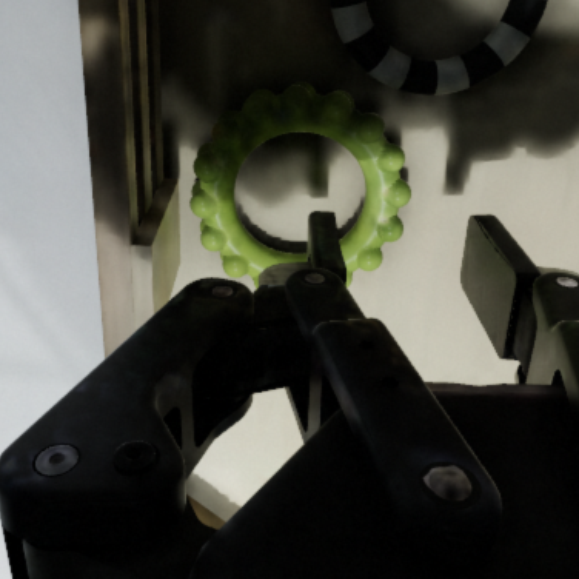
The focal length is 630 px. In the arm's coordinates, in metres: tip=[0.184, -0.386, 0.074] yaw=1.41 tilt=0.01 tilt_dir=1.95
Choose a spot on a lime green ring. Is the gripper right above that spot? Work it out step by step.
Lime green ring: pixel (230, 231)
Where the gripper would land: (382, 213)
Gap right in the picture ≈ -0.048 m
Gap up in the picture ≈ -0.007 m
Picture right, in the arm's axes = (cos(yaw), sin(yaw)) = (cos(1.41), sin(1.41)) = (0.160, 0.987)
Picture up, in the arm's axes = (-sin(yaw), cos(yaw)) = (-0.987, 0.160)
Move = gap right × picture right + gap up × picture up = -0.048 × (0.160, 0.987) + (-0.007) × (-0.987, 0.160) = (-0.001, -0.048) m
Goal = tip + move = (0.184, -0.386) + (-0.001, -0.048) = (0.183, -0.434) m
Distance to move = √((-0.001)² + (-0.048)²) = 0.048 m
Lined up (within 0.02 m)? 0.048 ≥ 0.02, so no
